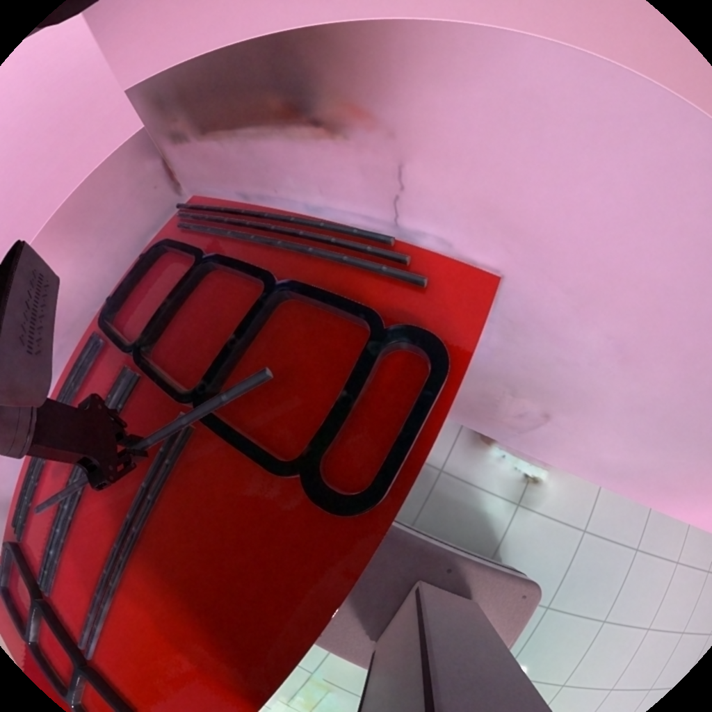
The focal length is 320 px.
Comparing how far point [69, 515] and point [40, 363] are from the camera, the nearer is point [40, 363].
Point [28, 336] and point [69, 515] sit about 37.8 cm from each other.
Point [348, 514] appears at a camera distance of 23.5 cm.
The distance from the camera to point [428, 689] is 18.6 cm.
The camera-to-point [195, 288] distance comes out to 39.5 cm.
